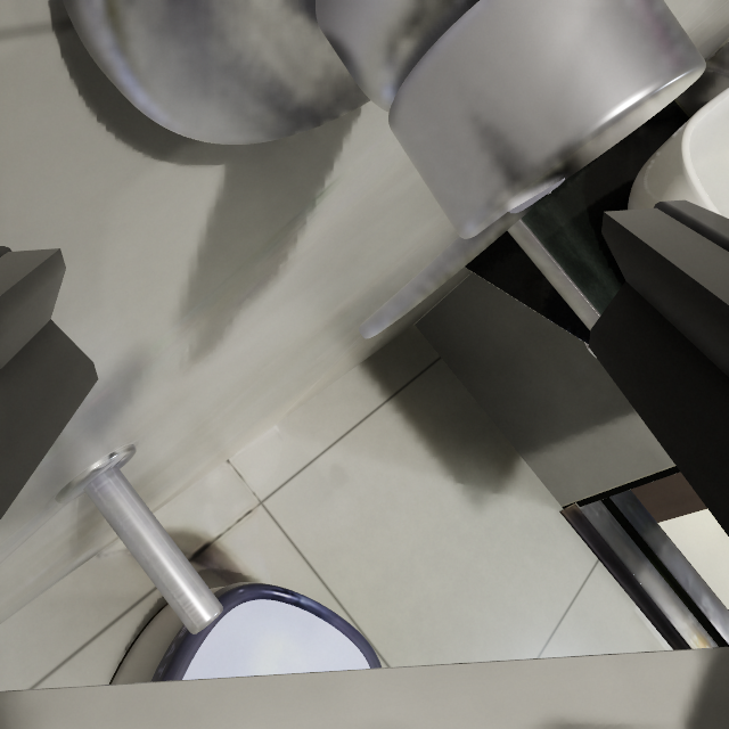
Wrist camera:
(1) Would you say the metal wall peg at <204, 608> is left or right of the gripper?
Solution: Left.
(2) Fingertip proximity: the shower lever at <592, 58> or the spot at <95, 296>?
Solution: The shower lever at <592, 58>.
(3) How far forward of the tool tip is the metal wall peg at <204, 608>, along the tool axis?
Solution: 8 inches.
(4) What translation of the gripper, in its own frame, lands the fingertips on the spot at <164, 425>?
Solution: 5 inches left / 9 inches down / 12 inches forward.
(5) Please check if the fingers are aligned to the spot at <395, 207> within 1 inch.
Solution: No.
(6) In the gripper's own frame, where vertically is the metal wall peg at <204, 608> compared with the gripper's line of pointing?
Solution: 12 inches down.
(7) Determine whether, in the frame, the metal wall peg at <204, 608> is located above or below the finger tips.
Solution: Below.
